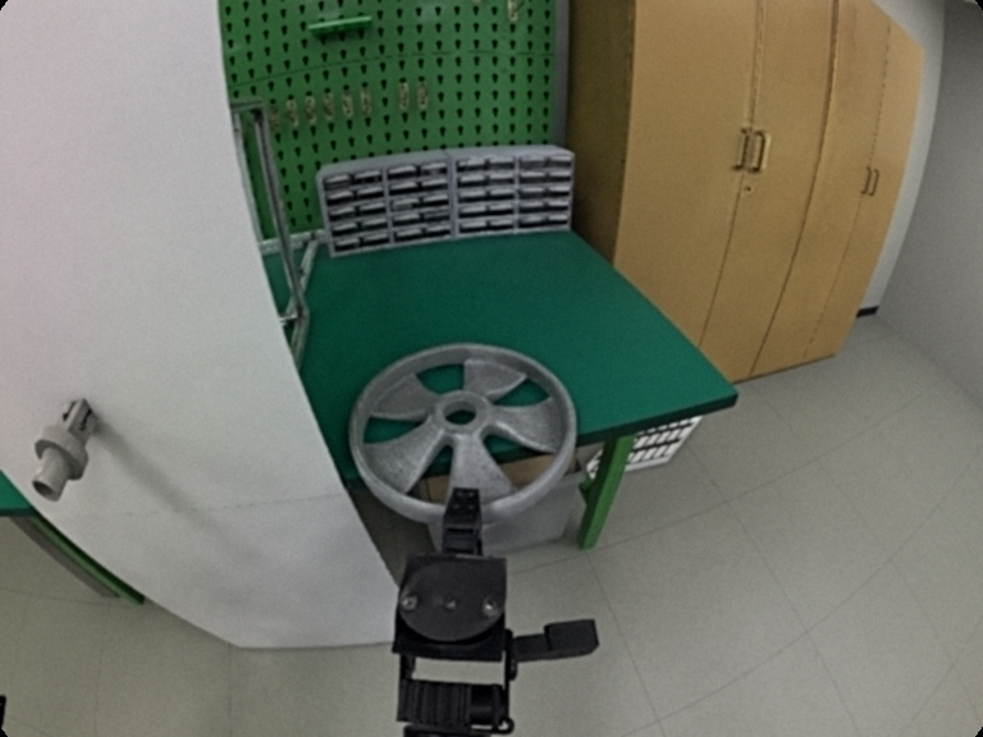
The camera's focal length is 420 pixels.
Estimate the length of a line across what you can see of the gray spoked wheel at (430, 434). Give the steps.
Real size ~ 27.8 cm
Opposite edges: (349, 434), (575, 434)
Size in pixels = 575 - 349 = 226 px
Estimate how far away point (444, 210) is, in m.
1.01
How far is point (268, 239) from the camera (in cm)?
105.7
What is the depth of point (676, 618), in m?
1.04
